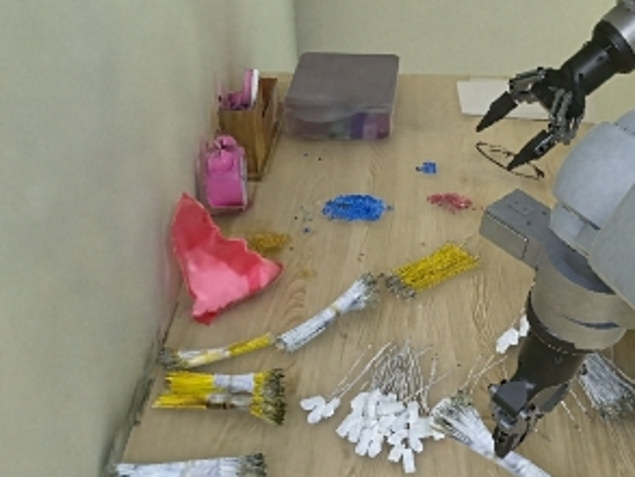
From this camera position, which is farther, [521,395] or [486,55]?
[486,55]

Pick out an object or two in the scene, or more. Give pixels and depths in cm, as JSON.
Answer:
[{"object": "plastic storage box", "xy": [330, 122], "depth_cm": 147.5}, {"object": "red plastic bag", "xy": [219, 280], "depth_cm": 109.2}]

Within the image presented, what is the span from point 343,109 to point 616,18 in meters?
0.530

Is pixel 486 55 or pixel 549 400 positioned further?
pixel 486 55

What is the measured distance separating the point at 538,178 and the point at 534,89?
11.48 inches

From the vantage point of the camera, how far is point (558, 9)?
234.7cm

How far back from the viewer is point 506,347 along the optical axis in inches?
39.77

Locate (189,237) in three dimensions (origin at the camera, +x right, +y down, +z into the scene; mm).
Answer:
(-153, 1, 1084)

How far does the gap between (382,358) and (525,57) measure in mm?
1624

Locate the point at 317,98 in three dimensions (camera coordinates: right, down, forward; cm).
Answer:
(0.2, -22.7, 149.0)

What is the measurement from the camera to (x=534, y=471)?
0.749 metres

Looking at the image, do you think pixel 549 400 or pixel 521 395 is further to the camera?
pixel 549 400

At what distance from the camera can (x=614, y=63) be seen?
1030mm

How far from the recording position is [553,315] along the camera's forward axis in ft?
2.010

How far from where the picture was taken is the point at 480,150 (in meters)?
1.419

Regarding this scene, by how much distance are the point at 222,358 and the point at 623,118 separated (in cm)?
58.9

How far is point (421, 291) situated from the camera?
1112 millimetres

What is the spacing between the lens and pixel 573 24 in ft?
7.754
